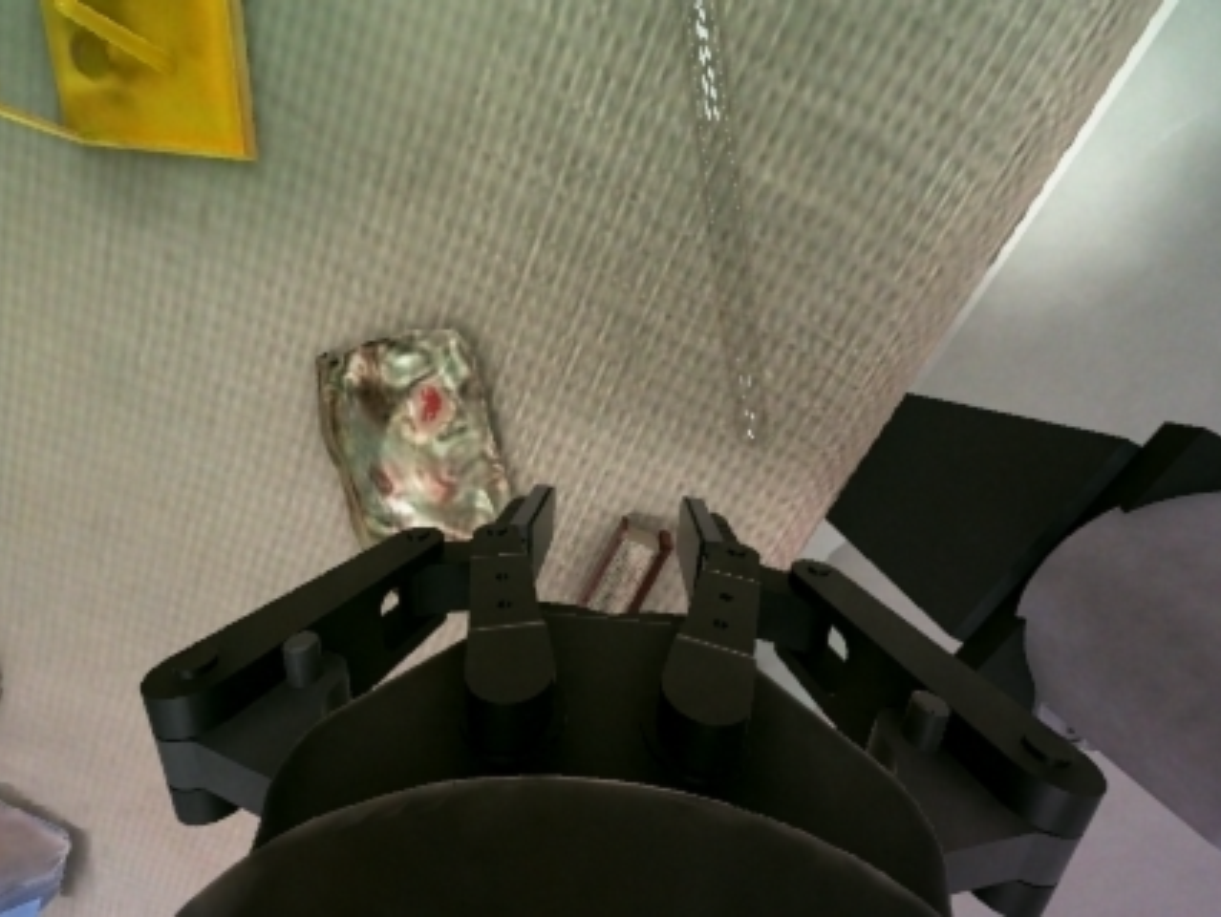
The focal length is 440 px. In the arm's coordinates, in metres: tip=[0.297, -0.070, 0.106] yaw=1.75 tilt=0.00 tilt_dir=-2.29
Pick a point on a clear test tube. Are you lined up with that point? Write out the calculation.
Clear test tube: at (706, 95)
Spot straight below the gripper: (621, 452)
Offset right in the image: about 0.024 m
Offset up in the image: about 0.160 m
Image right, in the arm's axes = (cos(yaw), sin(yaw)) = (cos(1.75), sin(1.75)) = (-0.178, 0.984)
Image up, in the arm's axes = (-sin(yaw), cos(yaw)) = (-0.984, -0.178)
Move = offset right * image right + offset up * image up = 0.024 * (-0.178, 0.984) + 0.160 * (-0.984, -0.178) = (-0.162, -0.005) m
Target = tip + move = (0.297, -0.070) + (-0.162, -0.005) = (0.135, -0.075) m
Length of the move = sqrt((-0.162)^2 + (-0.005)^2) = 0.162 m
Lined up (within 0.02 m)? 0.162 >= 0.02, so no
